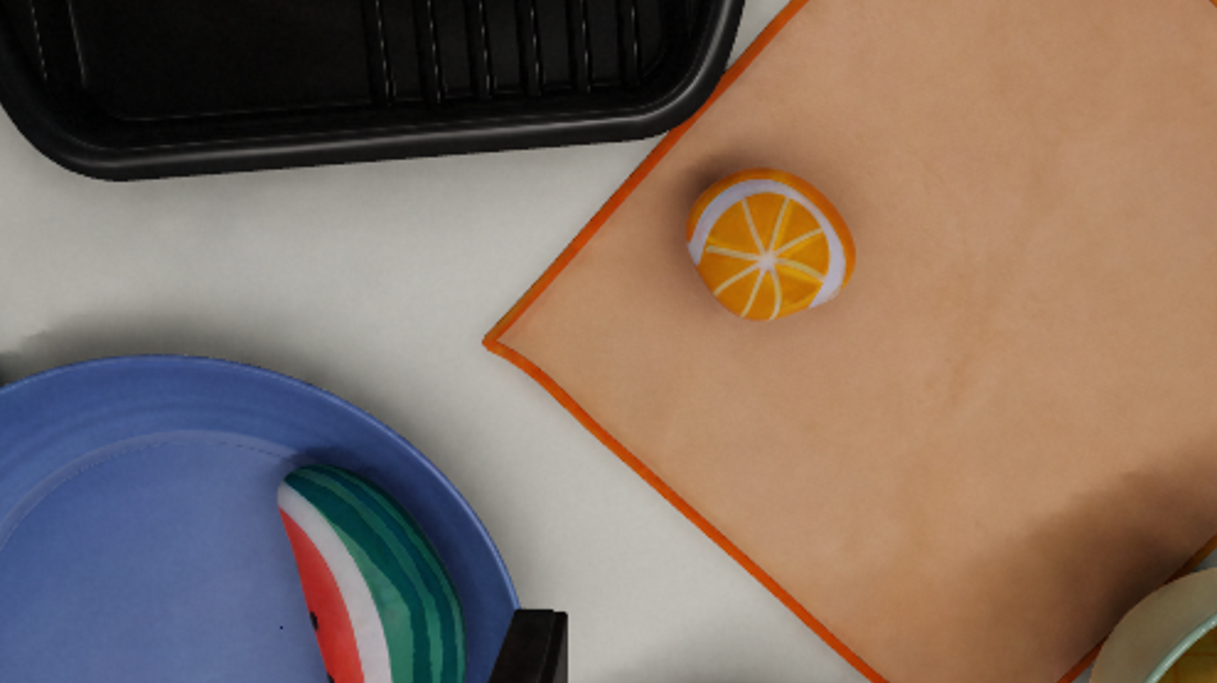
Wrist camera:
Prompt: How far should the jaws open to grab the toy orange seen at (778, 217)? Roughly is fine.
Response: 5 centimetres

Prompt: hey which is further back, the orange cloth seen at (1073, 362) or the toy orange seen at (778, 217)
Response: The orange cloth

